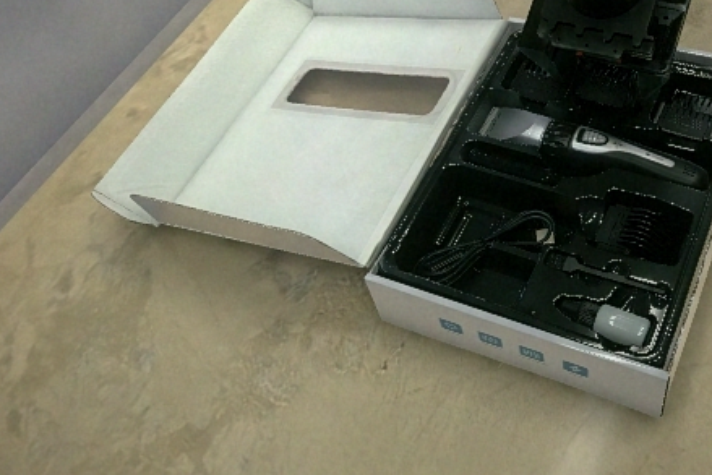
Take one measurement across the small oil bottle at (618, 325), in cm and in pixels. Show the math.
Real size ≈ 3.1 cm
Edge pixels: (596, 317), (645, 335)
Size in the image = √((645 - 596)² + (335 - 317)²) = 52 px
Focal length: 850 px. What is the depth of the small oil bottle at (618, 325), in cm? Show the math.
Distance = focal length × real size / size in the image = 850 × 3.1 / 52 = 50.7 cm
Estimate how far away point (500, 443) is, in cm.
55.2
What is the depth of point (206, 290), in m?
0.663
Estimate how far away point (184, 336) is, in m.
0.639
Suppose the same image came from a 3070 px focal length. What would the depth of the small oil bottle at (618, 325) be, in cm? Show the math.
Distance = focal length × real size / size in the image = 3070 × 3.1 / 52 = 183.0 cm
